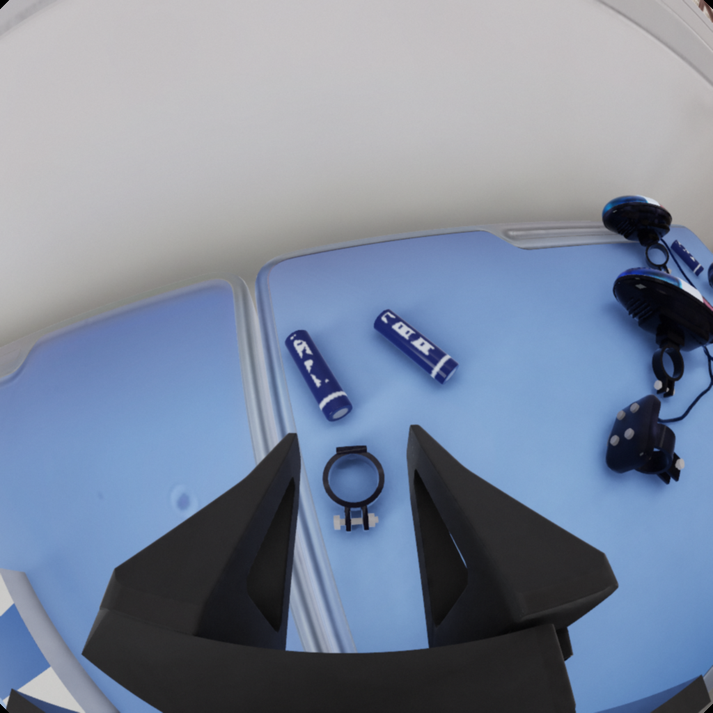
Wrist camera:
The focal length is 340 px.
Of point (310,356) and point (265,642), the one nearer the lens is point (265,642).
Relative to point (250,498), point (396,329) is further back by 11 cm.
The blue battery at (393,333) has a depth from the camera of 18 cm.
The black mounting clamp ring at (667,386) is at a depth of 17 cm.
Checking point (448,545) against point (335,388), the farther from the camera turns out to be point (335,388).
The real-world distance between the black mounting clamp ring at (667,386) and point (250,498) is approximately 26 cm.
The distance between the lens and point (678,356) is 16 cm.
